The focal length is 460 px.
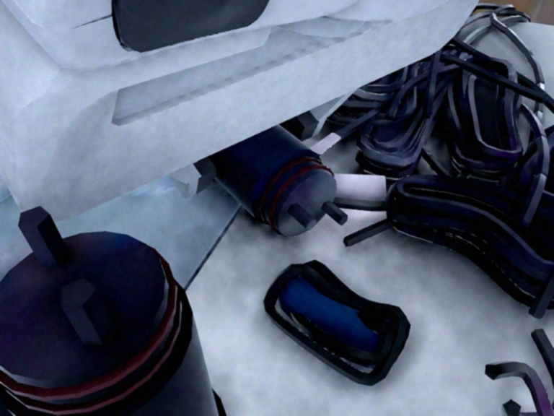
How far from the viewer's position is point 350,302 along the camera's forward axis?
0.173 m

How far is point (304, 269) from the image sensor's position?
179mm

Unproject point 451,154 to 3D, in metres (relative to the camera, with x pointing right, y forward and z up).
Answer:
(0.093, 0.246, 0.028)

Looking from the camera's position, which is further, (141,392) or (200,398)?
(200,398)

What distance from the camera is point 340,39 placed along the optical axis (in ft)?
0.515

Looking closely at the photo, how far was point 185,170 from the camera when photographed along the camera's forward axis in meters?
0.182

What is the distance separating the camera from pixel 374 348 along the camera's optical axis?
6.45 inches

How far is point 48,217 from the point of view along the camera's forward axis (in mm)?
87

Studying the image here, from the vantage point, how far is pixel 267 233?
220 millimetres

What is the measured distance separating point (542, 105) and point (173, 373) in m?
0.288

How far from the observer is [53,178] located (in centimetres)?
11.6

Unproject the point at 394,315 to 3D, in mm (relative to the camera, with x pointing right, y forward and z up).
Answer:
(41, 161, -37)

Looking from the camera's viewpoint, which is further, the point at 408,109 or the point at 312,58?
the point at 408,109

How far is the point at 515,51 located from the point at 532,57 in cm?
2.6

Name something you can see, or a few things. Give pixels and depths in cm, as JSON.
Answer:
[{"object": "small black hank", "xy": [369, 335], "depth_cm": 16.5}]

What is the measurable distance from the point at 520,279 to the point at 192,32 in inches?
6.12

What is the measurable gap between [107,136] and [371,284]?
0.412 feet

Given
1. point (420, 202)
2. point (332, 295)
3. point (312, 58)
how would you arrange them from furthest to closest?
1. point (420, 202)
2. point (332, 295)
3. point (312, 58)
